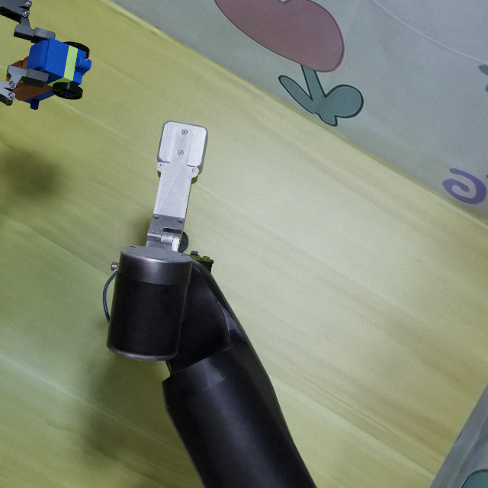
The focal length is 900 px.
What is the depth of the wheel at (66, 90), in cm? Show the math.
True span ≈ 2.6 cm
Edges: (52, 88), (82, 93)
Span in pixels = √((82 − 52)² + (93 − 88)²) = 30 px
Depth = focal length × true span / span in pixels = 900 × 2.6 / 30 = 78.0 cm
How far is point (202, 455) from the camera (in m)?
0.683
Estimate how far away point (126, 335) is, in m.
0.698
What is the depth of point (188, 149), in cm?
80.9
